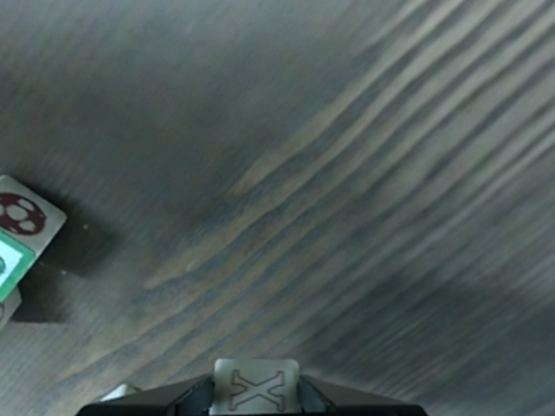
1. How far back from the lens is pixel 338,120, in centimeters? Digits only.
18.4
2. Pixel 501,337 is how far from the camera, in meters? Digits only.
0.232
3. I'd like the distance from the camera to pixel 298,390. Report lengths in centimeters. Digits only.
16.4
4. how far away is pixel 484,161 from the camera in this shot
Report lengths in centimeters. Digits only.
19.2
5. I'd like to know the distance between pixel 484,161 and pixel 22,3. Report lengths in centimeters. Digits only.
17.7
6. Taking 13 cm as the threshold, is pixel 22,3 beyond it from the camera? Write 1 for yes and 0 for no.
1
